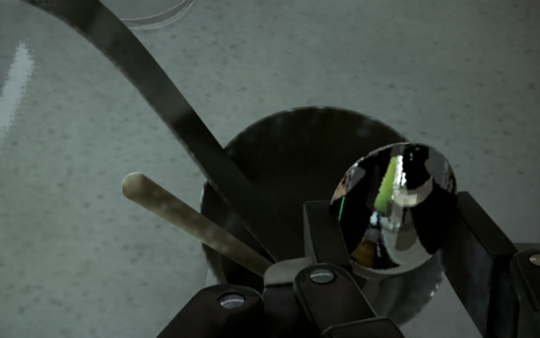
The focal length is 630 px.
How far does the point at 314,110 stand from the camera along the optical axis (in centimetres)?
21.9

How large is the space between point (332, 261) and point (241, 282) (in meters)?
0.222

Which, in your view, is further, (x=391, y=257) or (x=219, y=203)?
(x=219, y=203)

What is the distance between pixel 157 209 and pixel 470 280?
0.077 m

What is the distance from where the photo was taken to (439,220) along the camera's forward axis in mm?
156

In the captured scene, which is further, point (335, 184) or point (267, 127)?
point (335, 184)

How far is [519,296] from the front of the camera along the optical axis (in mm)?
121

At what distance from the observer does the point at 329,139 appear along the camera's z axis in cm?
23.1

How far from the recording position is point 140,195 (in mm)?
147

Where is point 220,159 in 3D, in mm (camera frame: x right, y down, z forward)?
(-16, -3, 201)

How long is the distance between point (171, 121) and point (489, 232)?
8.7 centimetres

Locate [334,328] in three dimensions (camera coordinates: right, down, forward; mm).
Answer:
(10, 26, 101)

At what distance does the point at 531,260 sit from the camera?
0.126 meters

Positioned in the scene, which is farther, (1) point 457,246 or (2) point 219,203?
(2) point 219,203

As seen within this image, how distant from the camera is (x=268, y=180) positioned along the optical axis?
251mm

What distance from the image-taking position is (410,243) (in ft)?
0.515

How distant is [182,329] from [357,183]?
0.057 metres
